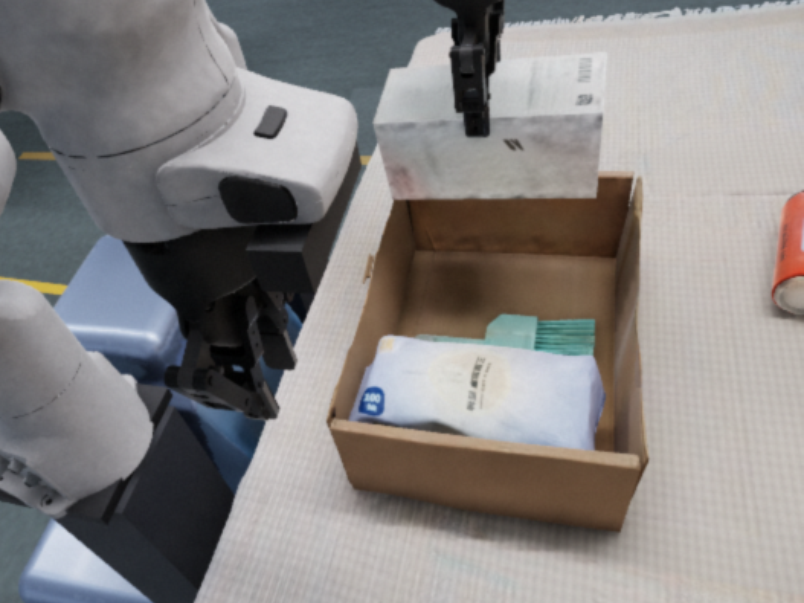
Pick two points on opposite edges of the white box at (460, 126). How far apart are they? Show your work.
True size ≈ 20.1 cm
Opposite edges: (373, 127), (602, 125)
Size in pixels = sqrt((602 - 373)^2 + (127 - 125)^2) = 229 px
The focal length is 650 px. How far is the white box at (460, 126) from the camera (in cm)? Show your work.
Depth = focal length * true size / size in pixels = 650 * 20.1 / 229 = 57.1 cm
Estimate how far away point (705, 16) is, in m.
1.070
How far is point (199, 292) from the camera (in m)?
0.320
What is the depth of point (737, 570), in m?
0.536
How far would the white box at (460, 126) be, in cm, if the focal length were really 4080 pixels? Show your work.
Depth = focal length * true size / size in pixels = 4080 * 20.1 / 229 = 358.1 cm
